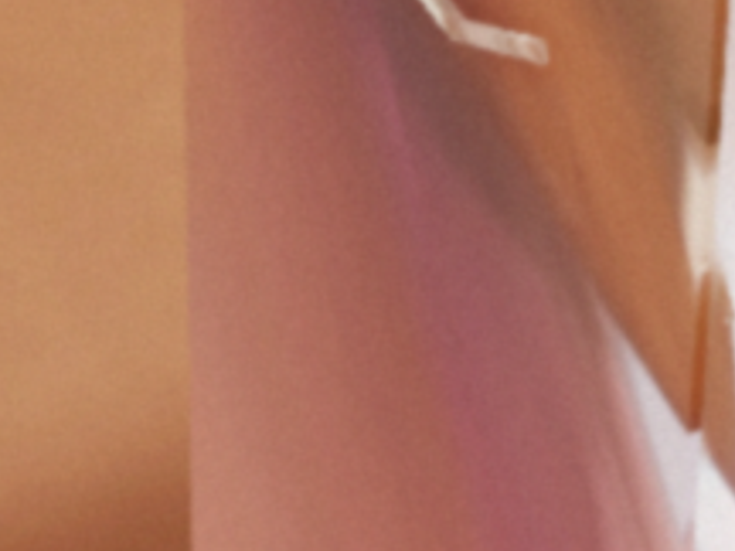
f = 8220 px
Measured from the camera, the point at x=352, y=443 is 2.56m away.
From the point at x=294, y=348 to the point at x=212, y=365 it is 0.11m.
The distance between the camera and the point at x=535, y=352 comes out to 2.34m.
From the viewpoint of this photo, the point at x=294, y=348 is 2.58m away.
The camera is separated from the point at x=379, y=212 by 2.44m.
Along the camera's viewing axis, the point at x=277, y=304 is 2.59m out.
